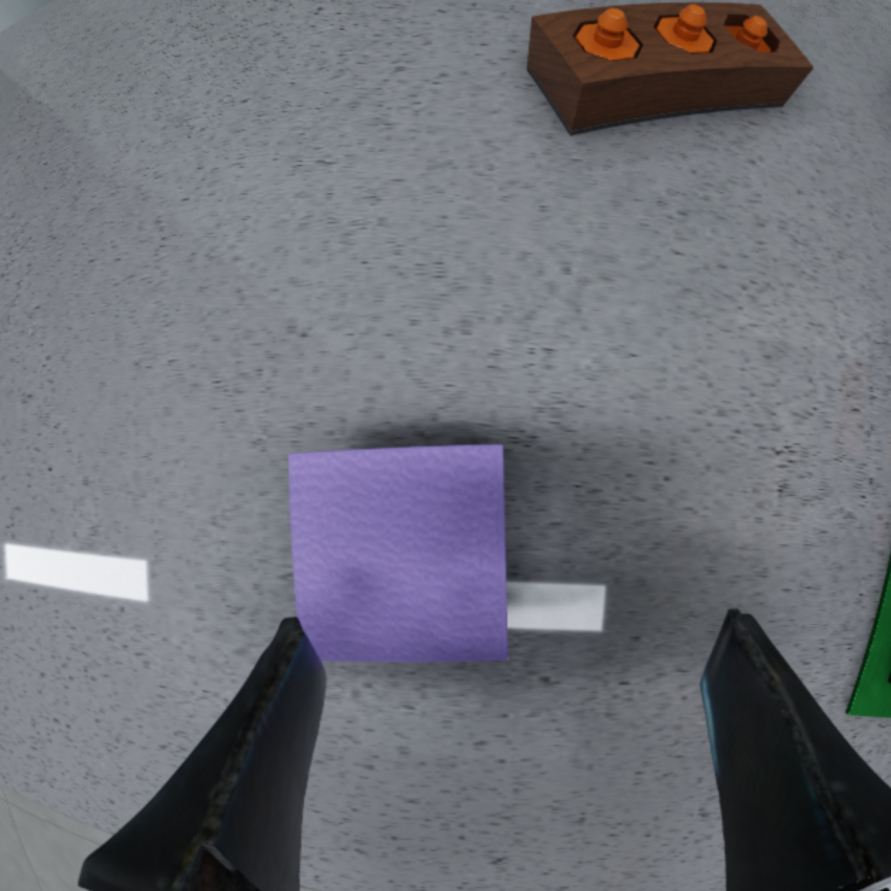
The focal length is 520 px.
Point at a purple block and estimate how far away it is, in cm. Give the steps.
Pixel: (405, 556)
Edge pixels: (395, 447), (401, 662)
Apparent size = sqrt((401 - 395)^2 + (662 - 447)^2) = 215 px
Physical size: about 5.8 cm
Depth = focal length * physical size / apparent size = 520 * 5.8 / 215 = 14.0 cm
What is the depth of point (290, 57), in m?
0.180
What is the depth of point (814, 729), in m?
0.076
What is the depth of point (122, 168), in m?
0.183
